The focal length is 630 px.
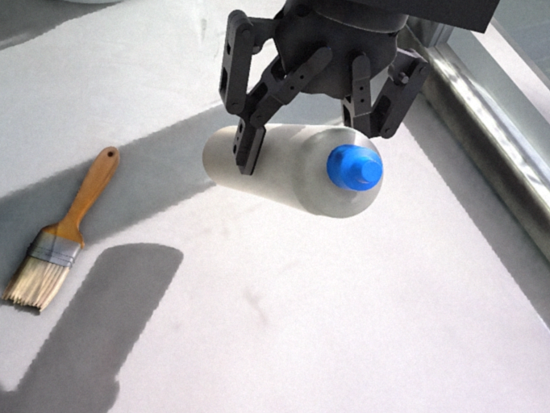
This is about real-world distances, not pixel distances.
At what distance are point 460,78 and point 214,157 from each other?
352mm

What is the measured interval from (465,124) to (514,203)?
106mm

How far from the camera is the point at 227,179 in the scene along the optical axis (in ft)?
1.664

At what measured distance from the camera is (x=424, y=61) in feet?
1.347

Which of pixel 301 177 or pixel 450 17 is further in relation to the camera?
pixel 301 177

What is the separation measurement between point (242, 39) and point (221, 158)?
5.87 inches

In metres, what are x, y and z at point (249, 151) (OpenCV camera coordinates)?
(-0.017, -0.037, 0.419)

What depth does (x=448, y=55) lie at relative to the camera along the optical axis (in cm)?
74.3

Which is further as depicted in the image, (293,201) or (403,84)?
(403,84)

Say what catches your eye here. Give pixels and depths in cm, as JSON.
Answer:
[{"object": "paint brush", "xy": [47, 263], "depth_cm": 56.7}, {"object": "white bottle", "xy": [303, 169], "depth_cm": 36.0}]

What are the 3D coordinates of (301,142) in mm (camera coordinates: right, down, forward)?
(15, -38, 371)

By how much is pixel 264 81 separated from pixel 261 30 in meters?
0.040

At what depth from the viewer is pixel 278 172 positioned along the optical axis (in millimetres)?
388

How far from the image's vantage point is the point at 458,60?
29.39 inches

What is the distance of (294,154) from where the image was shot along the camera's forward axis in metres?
0.369

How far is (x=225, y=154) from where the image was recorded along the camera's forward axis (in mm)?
495

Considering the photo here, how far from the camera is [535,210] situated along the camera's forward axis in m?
0.664

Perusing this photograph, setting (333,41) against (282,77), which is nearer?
(333,41)
